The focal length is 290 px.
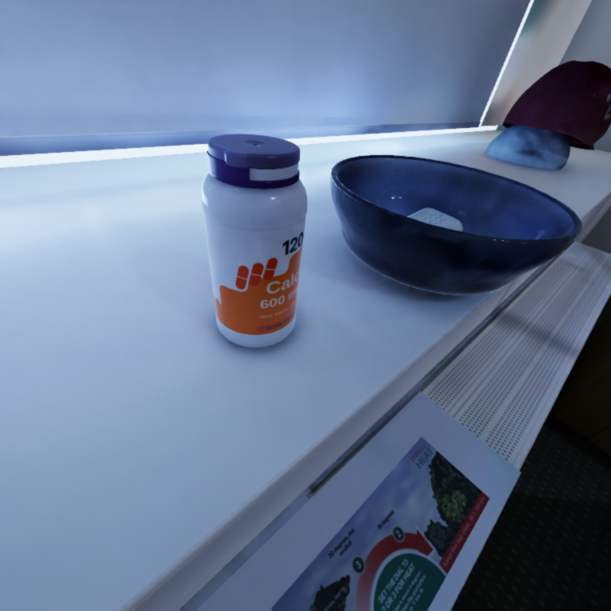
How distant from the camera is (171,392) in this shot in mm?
145

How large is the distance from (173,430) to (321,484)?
194 millimetres

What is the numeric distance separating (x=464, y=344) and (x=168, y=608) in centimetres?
43.4

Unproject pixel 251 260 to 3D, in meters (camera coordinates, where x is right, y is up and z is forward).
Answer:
(-0.024, 0.020, 0.131)

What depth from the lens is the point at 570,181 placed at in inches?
23.37

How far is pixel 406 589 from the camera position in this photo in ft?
0.722

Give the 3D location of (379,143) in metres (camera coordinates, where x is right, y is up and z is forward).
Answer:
(0.179, 0.394, 0.701)

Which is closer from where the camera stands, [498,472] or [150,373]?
[150,373]

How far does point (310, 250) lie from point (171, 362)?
0.521 feet

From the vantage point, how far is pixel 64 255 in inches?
8.79

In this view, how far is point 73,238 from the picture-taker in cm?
24.3

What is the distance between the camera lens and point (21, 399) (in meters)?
0.134

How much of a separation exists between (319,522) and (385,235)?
9.55 inches

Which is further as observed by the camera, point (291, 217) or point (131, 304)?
point (131, 304)

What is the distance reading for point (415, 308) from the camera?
0.713ft

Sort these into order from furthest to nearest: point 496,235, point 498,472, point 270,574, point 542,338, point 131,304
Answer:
point 542,338, point 498,472, point 496,235, point 270,574, point 131,304

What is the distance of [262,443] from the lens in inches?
5.12

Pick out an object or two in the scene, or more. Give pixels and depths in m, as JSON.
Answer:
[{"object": "dark red cap", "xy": [584, 98], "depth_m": 0.567}, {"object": "dark blue bowl", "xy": [363, 189], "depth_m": 0.294}]
